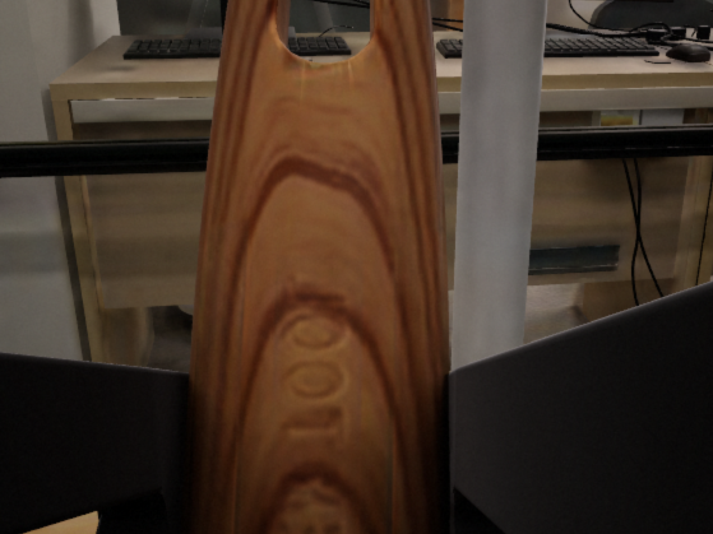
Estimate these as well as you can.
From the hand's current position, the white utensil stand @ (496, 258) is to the right.
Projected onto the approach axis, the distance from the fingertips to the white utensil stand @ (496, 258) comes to 123 millimeters.
